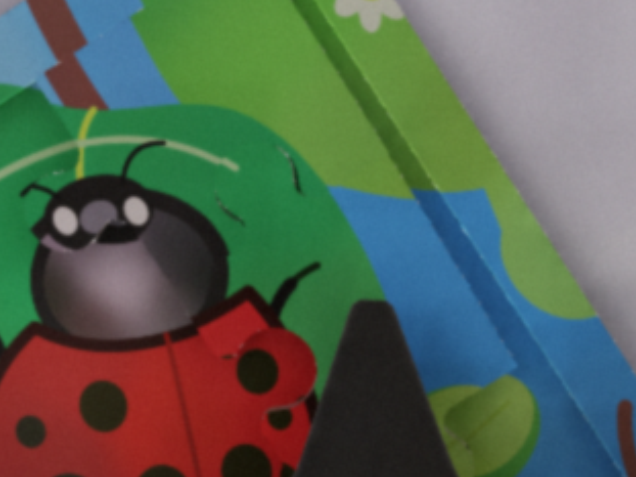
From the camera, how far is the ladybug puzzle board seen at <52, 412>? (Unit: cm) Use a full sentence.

The distance between the lens and the ladybug puzzle board seen at <52, 412> is 17.0 centimetres.

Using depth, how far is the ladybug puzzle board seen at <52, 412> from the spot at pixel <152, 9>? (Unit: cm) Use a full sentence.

In the real scene, the ladybug puzzle board seen at <52, 412> and the spot at pixel <152, 9> are separated by 6.9 centimetres, point to point.

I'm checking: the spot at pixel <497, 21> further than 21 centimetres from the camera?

No

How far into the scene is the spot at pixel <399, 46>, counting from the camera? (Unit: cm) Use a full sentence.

The camera sees the spot at pixel <399, 46> at a depth of 15.7 centimetres.

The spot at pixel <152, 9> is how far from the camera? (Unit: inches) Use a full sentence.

The spot at pixel <152, 9> lies at roughly 6.2 inches from the camera.

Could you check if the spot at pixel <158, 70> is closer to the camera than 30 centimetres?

Yes

